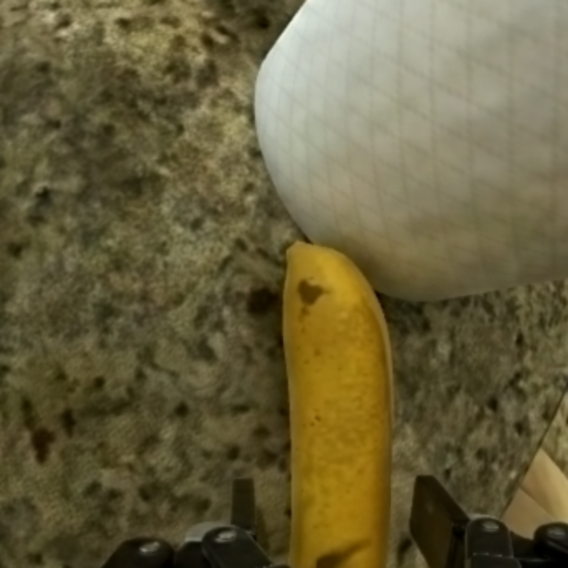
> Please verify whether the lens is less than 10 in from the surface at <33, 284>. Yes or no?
Yes.
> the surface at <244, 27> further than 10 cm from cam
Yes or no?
Yes.
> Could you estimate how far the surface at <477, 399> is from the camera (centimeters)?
About 22.2 cm.
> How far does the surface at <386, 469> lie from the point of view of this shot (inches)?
Maybe 6.3 in.
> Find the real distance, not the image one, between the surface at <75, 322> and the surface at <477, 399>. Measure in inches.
It's about 6.8 in.
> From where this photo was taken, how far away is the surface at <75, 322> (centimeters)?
About 15.8 cm from the camera.
